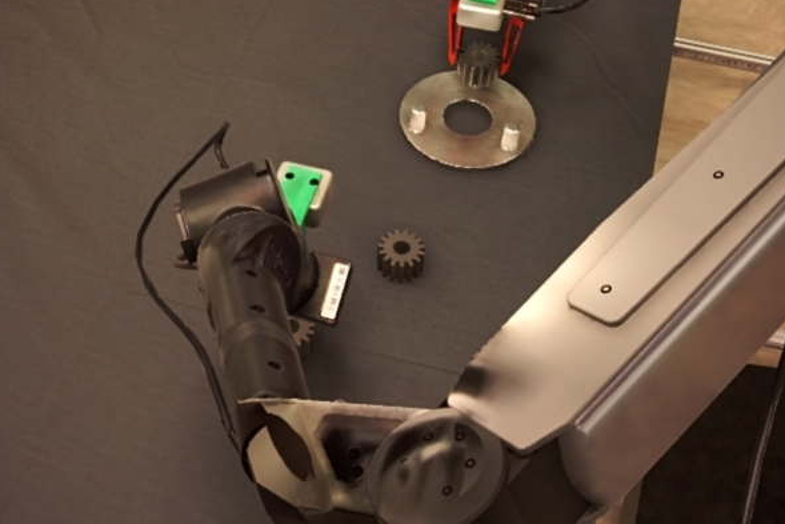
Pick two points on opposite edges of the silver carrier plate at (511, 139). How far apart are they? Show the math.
True span ≈ 13.6 cm
Edge pixels: (400, 112), (534, 133)
Span in the image = √((534 − 400)² + (133 − 112)²) = 136 px
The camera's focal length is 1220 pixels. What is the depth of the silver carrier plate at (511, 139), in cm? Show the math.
Distance from the camera = focal length × true span / span in the image = 1220 × 13.6 / 136 = 122.0 cm
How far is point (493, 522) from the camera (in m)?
0.519
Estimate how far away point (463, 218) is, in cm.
114.4
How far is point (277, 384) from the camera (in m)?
0.624
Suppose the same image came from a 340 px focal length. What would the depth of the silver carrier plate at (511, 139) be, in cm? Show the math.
Distance from the camera = focal length × true span / span in the image = 340 × 13.6 / 136 = 34.0 cm
